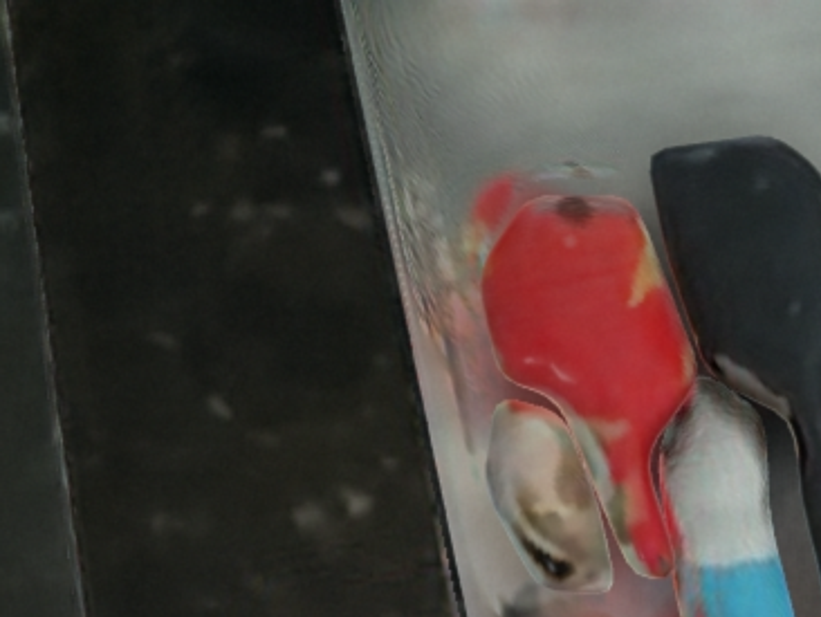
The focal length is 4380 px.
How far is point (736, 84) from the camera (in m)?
1.279
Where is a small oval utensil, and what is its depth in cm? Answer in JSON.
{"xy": [539, 519], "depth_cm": 112.5}
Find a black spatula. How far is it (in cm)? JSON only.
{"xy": [734, 263], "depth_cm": 120.2}
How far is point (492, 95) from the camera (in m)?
1.270
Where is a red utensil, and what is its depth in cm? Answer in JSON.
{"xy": [622, 328], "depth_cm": 118.0}
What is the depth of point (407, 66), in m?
1.255
